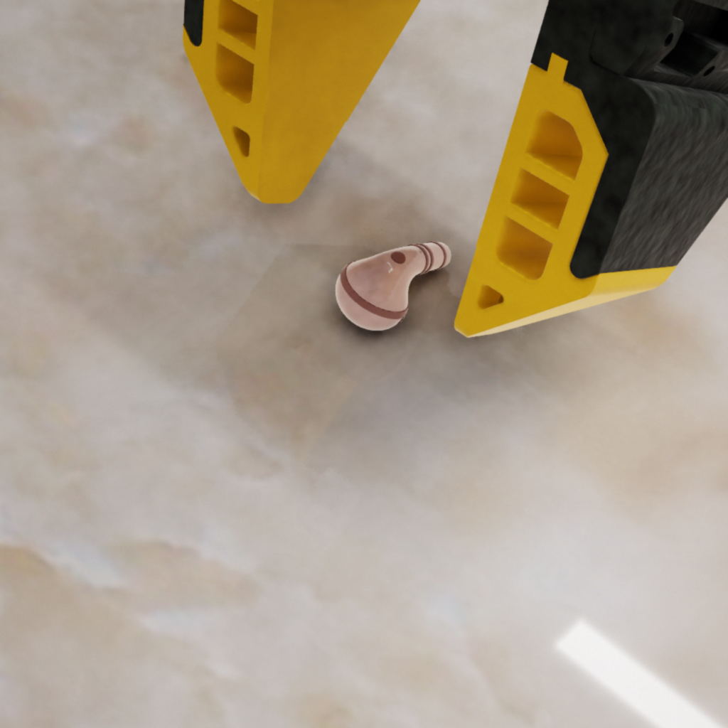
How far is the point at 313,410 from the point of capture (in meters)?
0.300

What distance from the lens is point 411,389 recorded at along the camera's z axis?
0.999ft

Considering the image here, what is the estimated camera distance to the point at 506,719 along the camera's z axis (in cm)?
25.2

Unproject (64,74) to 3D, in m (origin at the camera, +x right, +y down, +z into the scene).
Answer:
(-0.078, -0.075, 0.378)

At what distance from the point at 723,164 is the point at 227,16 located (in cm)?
10.5

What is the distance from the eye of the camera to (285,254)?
1.090 ft

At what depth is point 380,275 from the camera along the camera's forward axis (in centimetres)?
30.4

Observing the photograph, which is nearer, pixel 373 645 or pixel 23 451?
pixel 373 645

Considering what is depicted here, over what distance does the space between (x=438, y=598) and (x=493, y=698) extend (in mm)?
23

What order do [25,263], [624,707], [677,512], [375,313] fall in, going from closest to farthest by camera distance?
[624,707]
[677,512]
[375,313]
[25,263]

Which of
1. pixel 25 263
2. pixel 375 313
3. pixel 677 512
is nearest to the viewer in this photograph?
pixel 677 512

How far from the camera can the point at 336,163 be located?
354mm

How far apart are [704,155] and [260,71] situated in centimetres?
9.1

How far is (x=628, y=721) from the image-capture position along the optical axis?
252mm

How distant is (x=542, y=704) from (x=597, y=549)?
0.036 meters

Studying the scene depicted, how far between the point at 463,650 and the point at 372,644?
1.6 centimetres

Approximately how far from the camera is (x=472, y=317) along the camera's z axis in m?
0.282

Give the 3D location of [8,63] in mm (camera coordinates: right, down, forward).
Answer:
(-93, -79, 381)

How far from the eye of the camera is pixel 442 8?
40.0cm

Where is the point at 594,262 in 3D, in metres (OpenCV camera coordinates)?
(0.041, -0.018, 0.257)

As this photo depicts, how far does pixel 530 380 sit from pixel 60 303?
4.12 inches

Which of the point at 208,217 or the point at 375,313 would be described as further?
the point at 208,217

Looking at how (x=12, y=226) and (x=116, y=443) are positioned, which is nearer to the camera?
(x=116, y=443)
